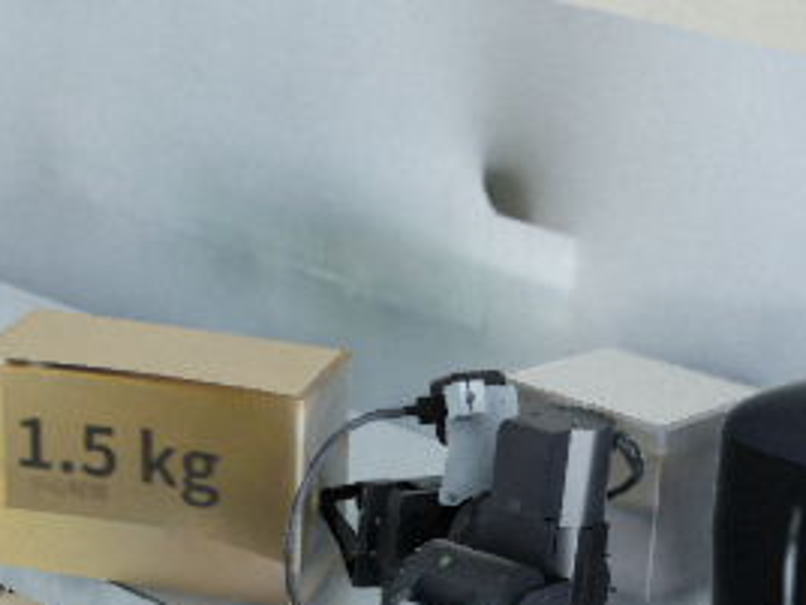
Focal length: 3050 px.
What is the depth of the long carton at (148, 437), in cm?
201.0
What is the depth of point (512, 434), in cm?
172.0
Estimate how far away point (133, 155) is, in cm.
243.0
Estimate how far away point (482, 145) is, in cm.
214.7
